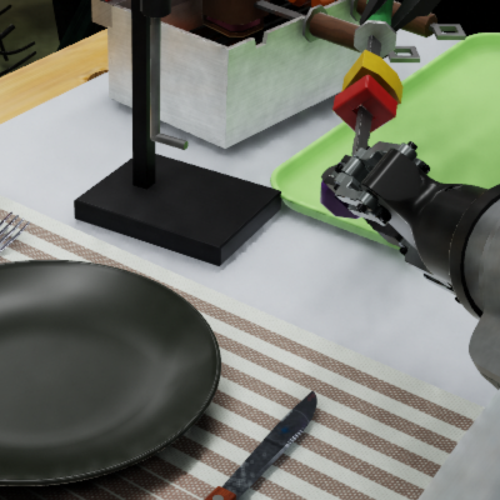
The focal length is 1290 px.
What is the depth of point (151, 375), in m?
0.75
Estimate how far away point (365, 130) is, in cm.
79.9
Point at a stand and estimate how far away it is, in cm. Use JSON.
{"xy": [121, 204], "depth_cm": 90.6}
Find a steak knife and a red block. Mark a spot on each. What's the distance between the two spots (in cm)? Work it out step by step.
Steak knife: pixel (258, 466), depth ≈ 69.2 cm
Red block: pixel (383, 109), depth ≈ 80.6 cm
Gap in the image plane ≈ 21.9 cm
Depth gap = 80.6 − 69.2 = 11.4 cm
Total distance = √(gap in the image plane² + depth gap²) = √(21.9² + 11.4²) = 24.7 cm
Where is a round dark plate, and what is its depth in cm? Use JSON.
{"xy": [103, 375], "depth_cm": 75.6}
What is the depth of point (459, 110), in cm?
107.8
